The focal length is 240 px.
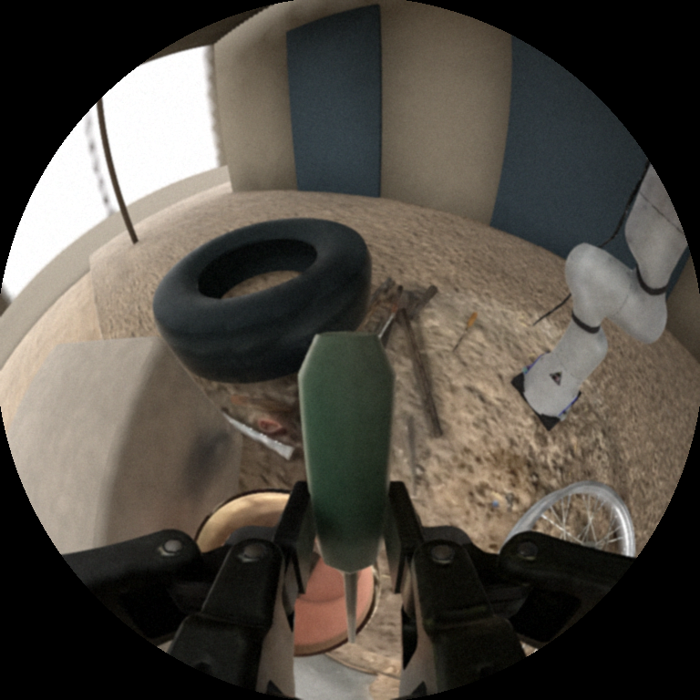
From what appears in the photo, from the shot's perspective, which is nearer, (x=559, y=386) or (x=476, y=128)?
(x=559, y=386)

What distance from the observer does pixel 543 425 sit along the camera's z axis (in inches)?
17.72

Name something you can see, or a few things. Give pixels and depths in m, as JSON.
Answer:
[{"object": "whitish-grey flared bar", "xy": [282, 450], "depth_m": 0.431}, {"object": "green handled screwdriver", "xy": [340, 483], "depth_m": 0.055}, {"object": "dark metal rod", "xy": [435, 423], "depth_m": 0.466}, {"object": "silver spoked motorcycle wheel", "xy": [547, 503], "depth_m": 0.283}, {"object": "large black tyre", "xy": [270, 332], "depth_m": 0.431}]

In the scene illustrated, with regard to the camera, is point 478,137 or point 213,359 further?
point 478,137

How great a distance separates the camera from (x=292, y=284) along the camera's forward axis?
478 millimetres

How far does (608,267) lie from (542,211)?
1.40 meters

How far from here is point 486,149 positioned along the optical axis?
3.392 ft

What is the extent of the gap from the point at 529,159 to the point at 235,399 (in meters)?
1.92

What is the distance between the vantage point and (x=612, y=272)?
0.22 meters

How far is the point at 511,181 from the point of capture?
3.488ft

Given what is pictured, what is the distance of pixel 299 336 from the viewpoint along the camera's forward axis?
466mm

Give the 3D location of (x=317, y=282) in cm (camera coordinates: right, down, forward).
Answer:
(-6.6, -13.8, 48.1)

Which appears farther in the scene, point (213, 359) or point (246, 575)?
point (213, 359)

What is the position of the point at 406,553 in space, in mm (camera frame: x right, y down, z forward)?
(13, 47, 42)

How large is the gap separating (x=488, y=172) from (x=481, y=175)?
0.172ft

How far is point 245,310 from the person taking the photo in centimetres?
42.9

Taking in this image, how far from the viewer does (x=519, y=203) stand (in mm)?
1128

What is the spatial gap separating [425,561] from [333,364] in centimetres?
4.6
